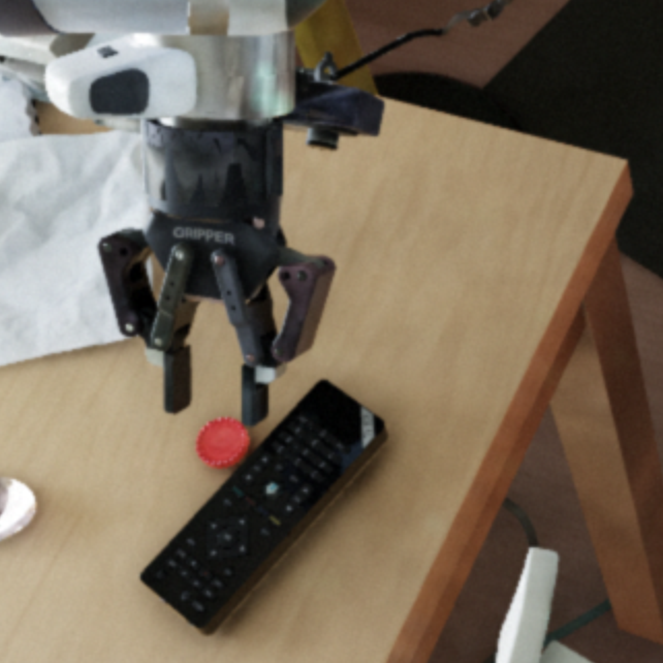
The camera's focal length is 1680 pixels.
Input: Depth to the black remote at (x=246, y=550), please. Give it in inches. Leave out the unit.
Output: 37.4
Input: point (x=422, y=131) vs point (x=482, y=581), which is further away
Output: point (x=482, y=581)
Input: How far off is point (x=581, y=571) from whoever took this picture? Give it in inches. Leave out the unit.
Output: 67.3
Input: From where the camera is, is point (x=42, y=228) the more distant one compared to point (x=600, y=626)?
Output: No.
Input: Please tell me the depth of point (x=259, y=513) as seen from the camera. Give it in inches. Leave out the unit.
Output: 37.8
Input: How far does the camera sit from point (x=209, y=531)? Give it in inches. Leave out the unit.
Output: 37.8
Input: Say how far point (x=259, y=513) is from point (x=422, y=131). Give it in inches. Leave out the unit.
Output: 11.5
